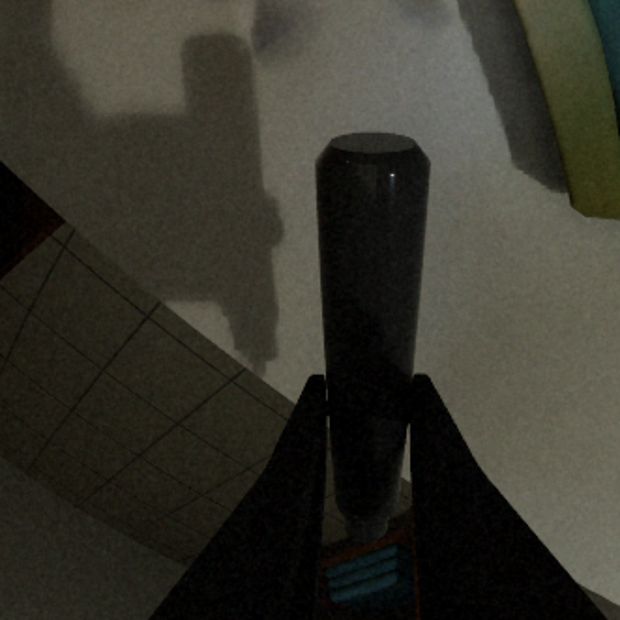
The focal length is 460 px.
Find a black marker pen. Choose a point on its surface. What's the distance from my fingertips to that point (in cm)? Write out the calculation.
Where the fingertips would meet: at (368, 388), depth ~ 11.1 cm
Black marker pen: at (369, 235), depth ~ 7.1 cm
Forward = object depth - fingertip depth = 7.1 - 11.1 = -4.0 cm
Right of the fingertips ~ -0.1 cm
Down from the fingertips ~ -3.0 cm
Distance = sqrt(forward**2 + right**2 + down**2) = sqrt((-4.0)**2 + (-0.1)**2 + (-3.0)**2) = 5.0 cm
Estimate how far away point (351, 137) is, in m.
0.074
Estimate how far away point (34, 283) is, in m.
1.332
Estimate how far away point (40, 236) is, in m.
0.852
